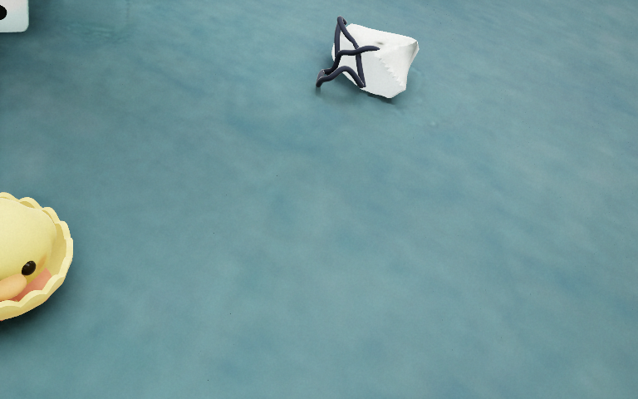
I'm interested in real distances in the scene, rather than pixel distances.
Measure the straight-line distance from point 473,237 to point 469,154.
about 2.5 inches
Report the point-to-point distance between point 357,348 and point 560,288.
about 4.1 inches
Which is further off, point 218,38 or point 560,288?
point 218,38
